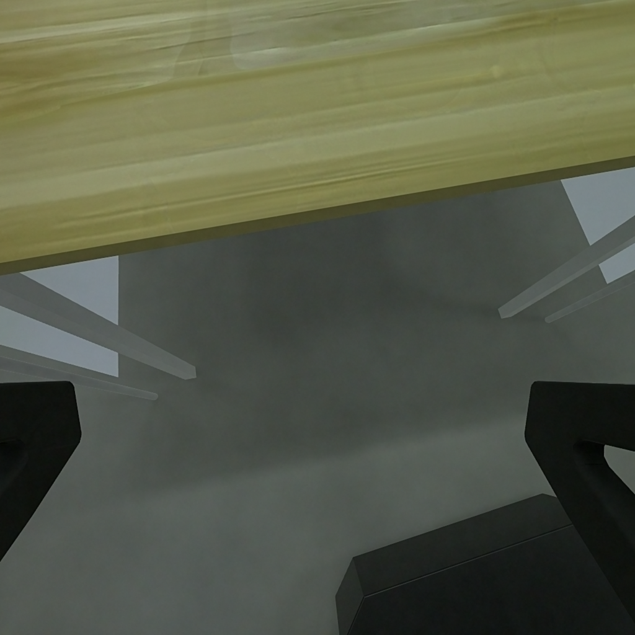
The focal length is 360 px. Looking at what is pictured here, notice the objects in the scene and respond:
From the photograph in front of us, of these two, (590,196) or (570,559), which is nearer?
(570,559)

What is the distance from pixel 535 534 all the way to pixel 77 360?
34.00 inches

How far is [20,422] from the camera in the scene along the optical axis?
0.064m

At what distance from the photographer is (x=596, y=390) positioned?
0.060 m

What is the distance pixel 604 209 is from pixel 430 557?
2.574ft

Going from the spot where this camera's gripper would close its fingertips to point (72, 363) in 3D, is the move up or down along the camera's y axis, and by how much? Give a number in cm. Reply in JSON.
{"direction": "down", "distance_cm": 5.2}

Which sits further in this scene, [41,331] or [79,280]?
[79,280]

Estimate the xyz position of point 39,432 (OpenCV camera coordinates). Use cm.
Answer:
(-5.3, 2.2, 6.9)

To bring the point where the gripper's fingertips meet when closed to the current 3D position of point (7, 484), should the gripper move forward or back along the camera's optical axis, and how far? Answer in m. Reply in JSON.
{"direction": "back", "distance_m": 0.018}

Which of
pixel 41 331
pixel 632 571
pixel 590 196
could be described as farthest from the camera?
pixel 590 196

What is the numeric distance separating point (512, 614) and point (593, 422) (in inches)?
31.75

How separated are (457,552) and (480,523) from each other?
5.66 inches

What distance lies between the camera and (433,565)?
2.202 feet

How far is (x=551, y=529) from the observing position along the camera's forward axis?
2.194 feet

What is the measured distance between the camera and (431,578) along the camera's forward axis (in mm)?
641

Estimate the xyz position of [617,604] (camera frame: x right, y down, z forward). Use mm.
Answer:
(525, 501, 630)

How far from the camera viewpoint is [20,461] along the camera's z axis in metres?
0.065

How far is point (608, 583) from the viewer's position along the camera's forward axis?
639mm

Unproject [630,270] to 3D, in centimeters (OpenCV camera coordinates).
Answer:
(61.0, -9.2, 70.2)

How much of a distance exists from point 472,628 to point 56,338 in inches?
32.72

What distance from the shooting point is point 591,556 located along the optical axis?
65.2cm

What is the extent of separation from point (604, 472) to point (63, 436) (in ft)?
0.343

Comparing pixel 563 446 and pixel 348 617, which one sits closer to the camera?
pixel 563 446

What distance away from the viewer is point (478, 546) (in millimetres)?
691

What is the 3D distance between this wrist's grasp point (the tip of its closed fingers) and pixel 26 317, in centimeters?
56.8

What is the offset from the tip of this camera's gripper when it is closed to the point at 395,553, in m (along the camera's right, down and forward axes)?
(0.173, 0.489, 0.698)

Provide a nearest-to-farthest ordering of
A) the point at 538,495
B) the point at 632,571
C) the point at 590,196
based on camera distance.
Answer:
the point at 632,571
the point at 590,196
the point at 538,495
